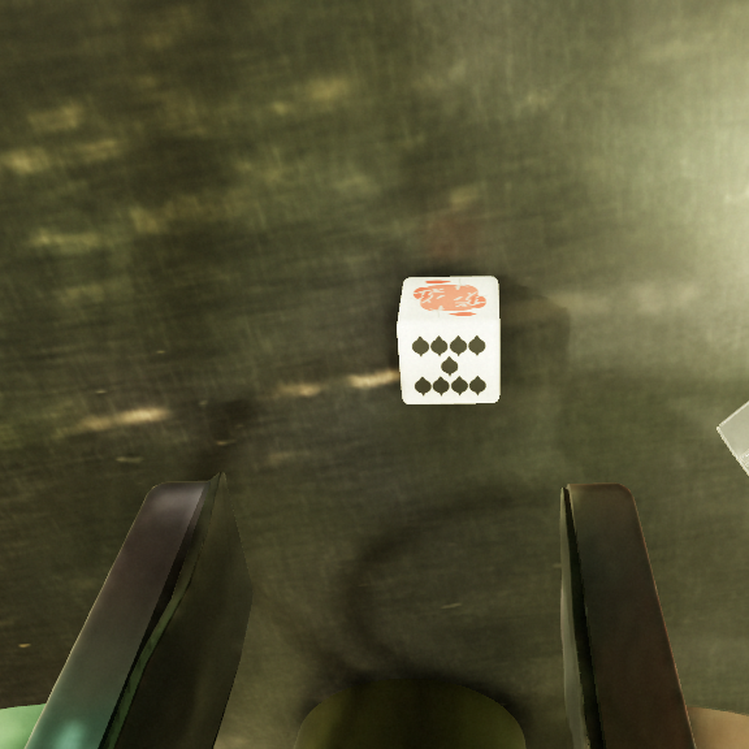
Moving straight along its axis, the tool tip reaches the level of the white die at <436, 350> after 4.4 cm.
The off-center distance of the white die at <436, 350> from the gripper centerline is 0.1 cm to the right.
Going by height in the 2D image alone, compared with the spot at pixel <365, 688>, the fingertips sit higher.
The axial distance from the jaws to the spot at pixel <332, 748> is 4.5 cm.
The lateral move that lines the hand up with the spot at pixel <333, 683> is 2.9 cm to the left.
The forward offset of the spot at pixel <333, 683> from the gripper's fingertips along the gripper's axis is 6.1 cm.
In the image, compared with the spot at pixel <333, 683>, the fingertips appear higher.
